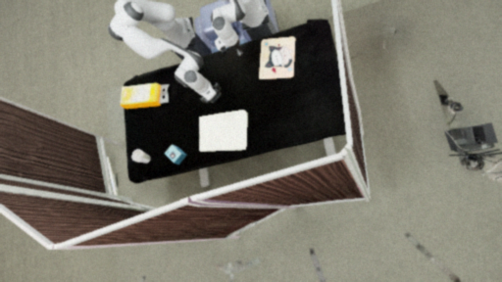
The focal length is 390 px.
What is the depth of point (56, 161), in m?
2.570
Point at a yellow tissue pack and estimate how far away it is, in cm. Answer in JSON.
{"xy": [138, 97], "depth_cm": 247.2}
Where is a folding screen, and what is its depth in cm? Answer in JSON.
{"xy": [32, 183], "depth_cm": 228.4}
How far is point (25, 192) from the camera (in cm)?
169.1
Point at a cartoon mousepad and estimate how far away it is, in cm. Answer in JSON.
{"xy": [282, 71], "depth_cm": 229.6}
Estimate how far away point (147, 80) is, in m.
2.582
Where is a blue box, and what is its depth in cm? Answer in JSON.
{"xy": [180, 155], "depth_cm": 229.9}
